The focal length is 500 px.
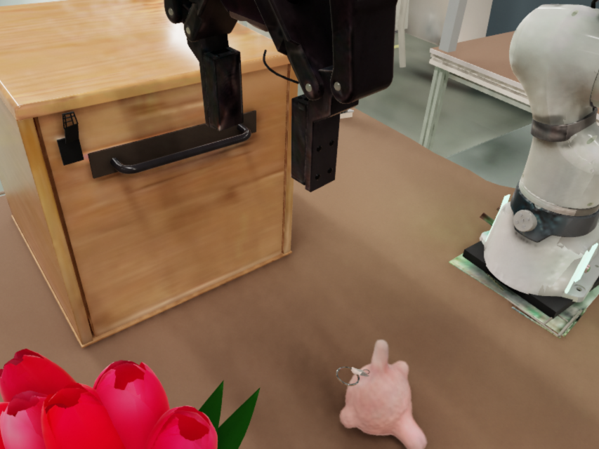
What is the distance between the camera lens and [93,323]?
25.67 inches

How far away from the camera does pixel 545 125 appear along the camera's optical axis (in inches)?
25.40

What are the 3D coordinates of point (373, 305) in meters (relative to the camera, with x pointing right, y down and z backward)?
(0.111, 0.121, -0.744)

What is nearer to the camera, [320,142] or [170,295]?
[320,142]

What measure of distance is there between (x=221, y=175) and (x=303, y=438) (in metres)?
0.337

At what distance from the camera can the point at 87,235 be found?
580 mm

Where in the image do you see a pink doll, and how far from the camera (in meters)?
(390, 408), 0.532 meters

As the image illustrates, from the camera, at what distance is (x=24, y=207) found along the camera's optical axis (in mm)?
670

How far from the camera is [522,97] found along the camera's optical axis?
5.079 ft

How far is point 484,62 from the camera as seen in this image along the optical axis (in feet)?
5.476

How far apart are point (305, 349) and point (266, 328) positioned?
6.5 centimetres

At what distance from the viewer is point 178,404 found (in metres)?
0.599

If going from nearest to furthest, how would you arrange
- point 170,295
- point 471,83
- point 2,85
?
point 2,85 < point 170,295 < point 471,83

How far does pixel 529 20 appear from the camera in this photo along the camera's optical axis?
63.0cm

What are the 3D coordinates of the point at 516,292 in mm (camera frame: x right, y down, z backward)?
(337, 106, -773)

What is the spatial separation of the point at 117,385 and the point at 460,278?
2.153 ft

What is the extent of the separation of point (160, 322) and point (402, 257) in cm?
39.6

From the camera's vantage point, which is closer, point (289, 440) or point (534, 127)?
point (289, 440)
